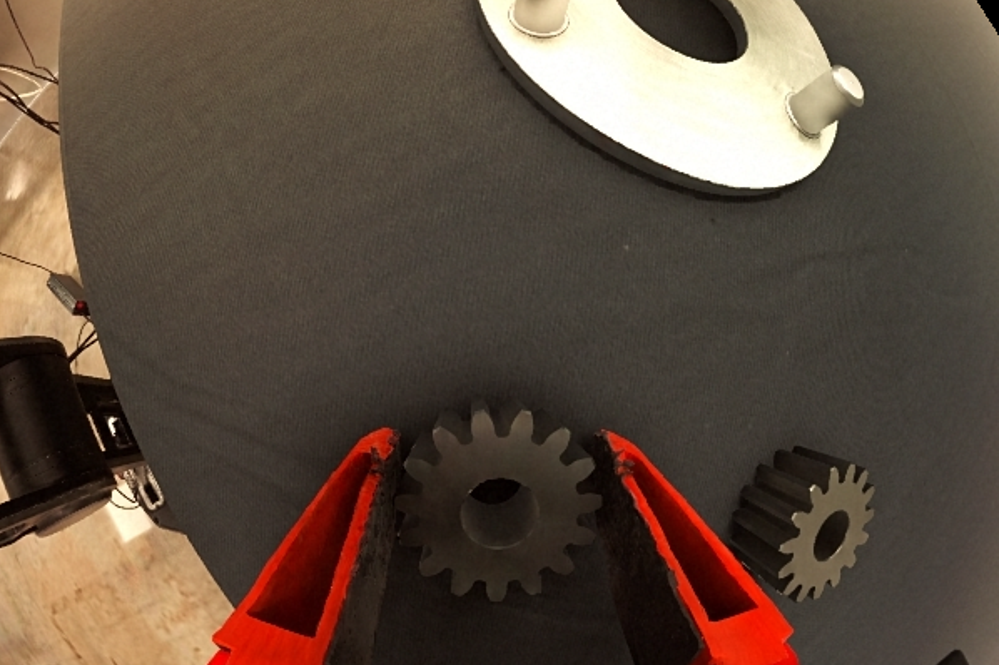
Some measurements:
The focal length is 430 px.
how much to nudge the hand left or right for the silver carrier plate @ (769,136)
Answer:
right 8.5 centimetres
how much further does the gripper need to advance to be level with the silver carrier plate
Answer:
3.9 centimetres
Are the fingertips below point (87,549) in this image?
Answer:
no
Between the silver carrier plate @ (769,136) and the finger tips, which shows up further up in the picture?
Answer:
the silver carrier plate @ (769,136)
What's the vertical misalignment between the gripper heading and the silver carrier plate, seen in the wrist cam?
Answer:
up 8.4 centimetres
